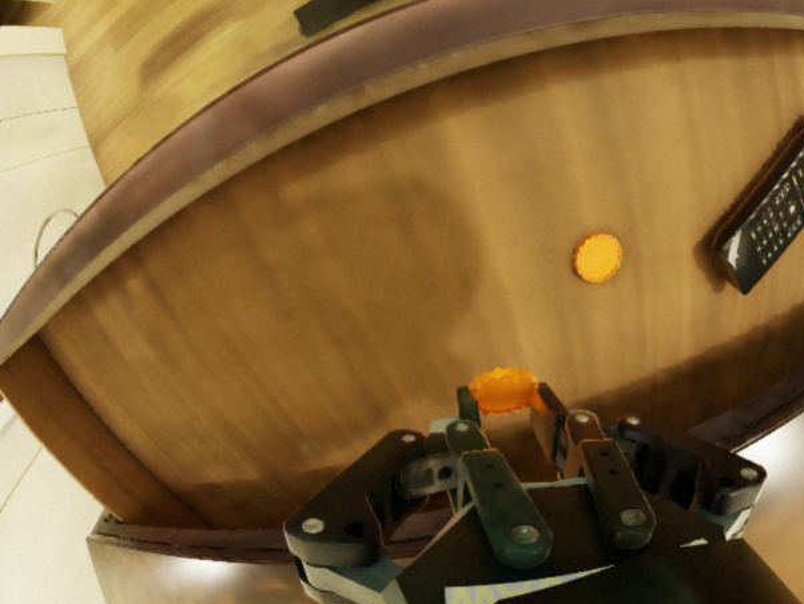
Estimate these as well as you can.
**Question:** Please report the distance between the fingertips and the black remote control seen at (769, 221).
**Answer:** Approx. 227 millimeters

